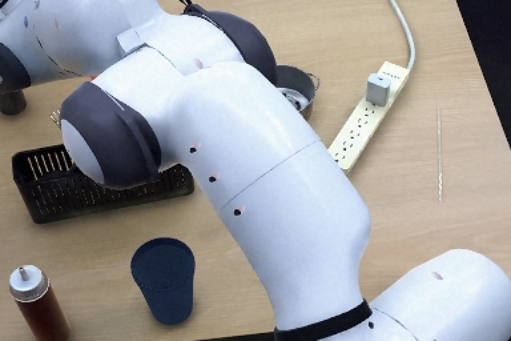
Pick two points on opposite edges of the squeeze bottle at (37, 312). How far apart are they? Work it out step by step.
Actual size ≈ 4.8 cm
Opposite edges: (25, 319), (59, 302)
Apparent size = √((59 - 25)² + (319 - 302)²) = 38 px
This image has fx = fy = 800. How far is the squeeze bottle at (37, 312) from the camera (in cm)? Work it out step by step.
Distance = focal length · actual size / apparent size = 800 · 4.8 / 38 = 101.1 cm
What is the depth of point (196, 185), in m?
1.301
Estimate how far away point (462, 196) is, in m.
1.311
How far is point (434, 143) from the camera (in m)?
1.373
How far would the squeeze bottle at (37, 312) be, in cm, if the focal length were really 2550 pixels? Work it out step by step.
Distance = focal length · actual size / apparent size = 2550 · 4.8 / 38 = 322.1 cm
